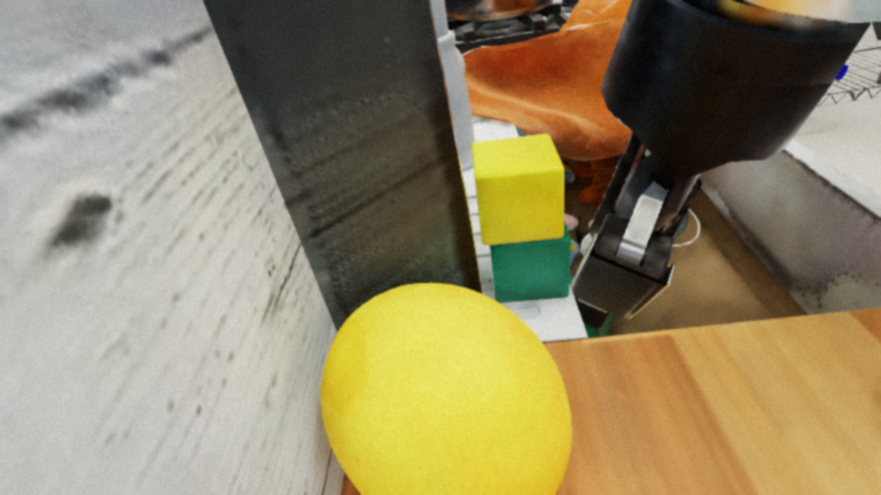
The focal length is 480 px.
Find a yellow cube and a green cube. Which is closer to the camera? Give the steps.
Yellow cube: pixel (523, 180), depth ≈ 15.9 cm
Green cube: pixel (516, 281), depth ≈ 18.5 cm
Depths: 15.9 < 18.5
Closer: yellow cube
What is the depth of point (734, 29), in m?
0.145
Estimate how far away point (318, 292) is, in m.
0.143
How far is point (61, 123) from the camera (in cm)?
6.0
